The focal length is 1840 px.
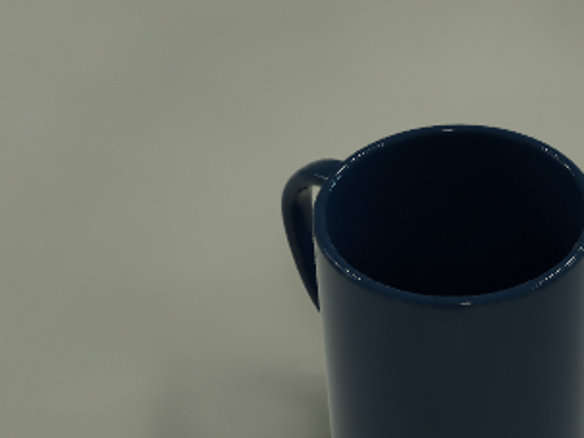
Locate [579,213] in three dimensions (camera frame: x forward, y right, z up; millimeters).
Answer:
(522, 82, 2)

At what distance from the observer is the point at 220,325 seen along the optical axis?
2.050ft

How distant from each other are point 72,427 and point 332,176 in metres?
0.131

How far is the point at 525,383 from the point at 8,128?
0.290 meters

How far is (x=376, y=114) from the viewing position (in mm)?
711

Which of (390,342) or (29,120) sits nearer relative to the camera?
(390,342)

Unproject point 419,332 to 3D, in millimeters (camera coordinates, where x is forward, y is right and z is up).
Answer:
(491, 34, -30)

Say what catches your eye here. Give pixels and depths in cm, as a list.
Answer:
- blue mug [455, 240]: 56.7 cm

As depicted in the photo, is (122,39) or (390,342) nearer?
(390,342)

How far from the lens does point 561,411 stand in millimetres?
522

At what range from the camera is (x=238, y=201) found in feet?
2.218

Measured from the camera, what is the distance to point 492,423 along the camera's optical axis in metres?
0.511

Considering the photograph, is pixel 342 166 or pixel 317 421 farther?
pixel 317 421

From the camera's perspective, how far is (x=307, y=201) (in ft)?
1.883

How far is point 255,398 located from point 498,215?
0.337 feet

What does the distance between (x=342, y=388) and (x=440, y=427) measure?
33 mm

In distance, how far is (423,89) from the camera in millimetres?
721

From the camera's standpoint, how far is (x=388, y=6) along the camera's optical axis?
769mm
